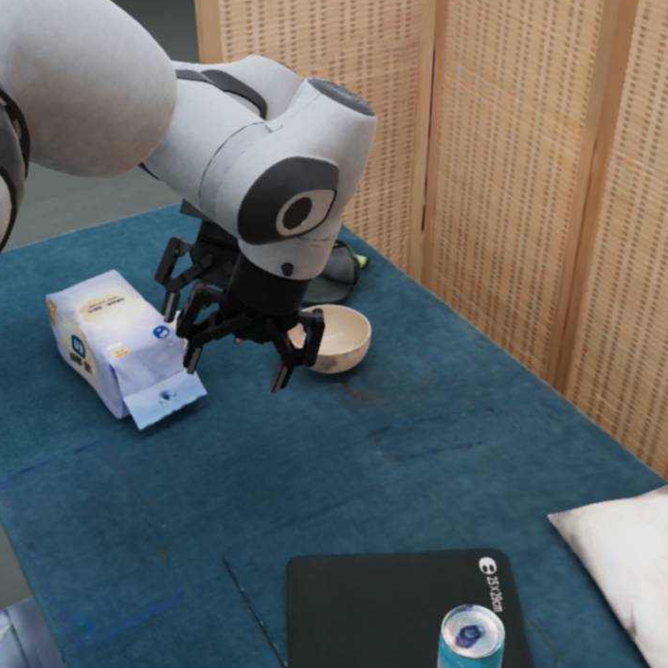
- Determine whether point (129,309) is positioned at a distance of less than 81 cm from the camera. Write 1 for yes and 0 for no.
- 0
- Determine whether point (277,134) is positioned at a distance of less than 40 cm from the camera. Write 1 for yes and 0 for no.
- 0
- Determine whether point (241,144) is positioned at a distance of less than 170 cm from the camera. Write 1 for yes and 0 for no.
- 1
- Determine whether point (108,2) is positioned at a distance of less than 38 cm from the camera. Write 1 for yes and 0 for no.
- 0
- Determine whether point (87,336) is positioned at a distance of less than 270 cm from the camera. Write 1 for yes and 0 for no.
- 1
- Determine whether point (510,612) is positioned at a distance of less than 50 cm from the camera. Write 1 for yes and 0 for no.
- 0
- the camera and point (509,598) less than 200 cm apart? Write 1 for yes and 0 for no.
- 1
